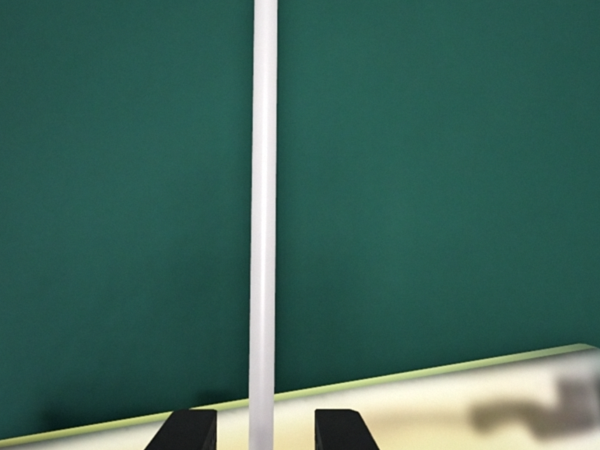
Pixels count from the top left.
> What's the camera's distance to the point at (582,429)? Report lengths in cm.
8.0 cm
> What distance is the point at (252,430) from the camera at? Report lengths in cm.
7.3 cm
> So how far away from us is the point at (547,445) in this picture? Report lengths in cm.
8.0 cm
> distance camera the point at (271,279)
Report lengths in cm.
7.5 cm
